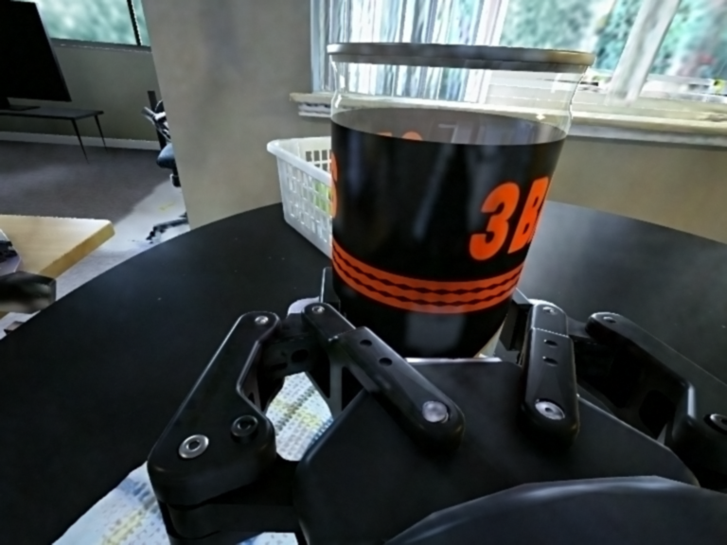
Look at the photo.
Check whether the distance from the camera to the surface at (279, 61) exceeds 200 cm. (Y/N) N.
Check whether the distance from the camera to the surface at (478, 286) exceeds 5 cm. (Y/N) Y.
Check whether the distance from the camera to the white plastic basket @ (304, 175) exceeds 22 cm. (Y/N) Y.
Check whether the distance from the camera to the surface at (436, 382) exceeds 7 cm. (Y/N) Y.
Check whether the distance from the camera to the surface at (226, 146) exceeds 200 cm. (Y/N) N.
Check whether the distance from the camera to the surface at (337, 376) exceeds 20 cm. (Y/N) N.
